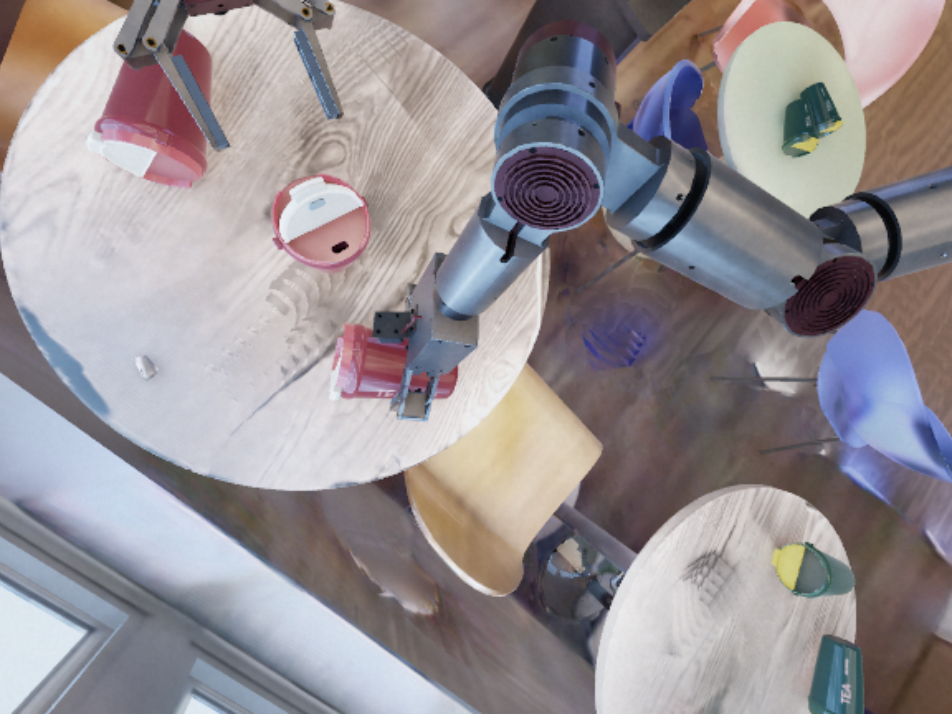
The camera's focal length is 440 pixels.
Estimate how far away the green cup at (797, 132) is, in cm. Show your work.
Real span ≈ 15.5 cm
Endpoints: (790, 102), (803, 156)
Apparent span = √((803 - 790)² + (156 - 102)²) = 56 px
Depth = focal length · real span / apparent span = 440 · 15.5 / 56 = 121.8 cm
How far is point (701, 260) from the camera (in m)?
0.285
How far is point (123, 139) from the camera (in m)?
0.396
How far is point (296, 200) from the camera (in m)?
0.368
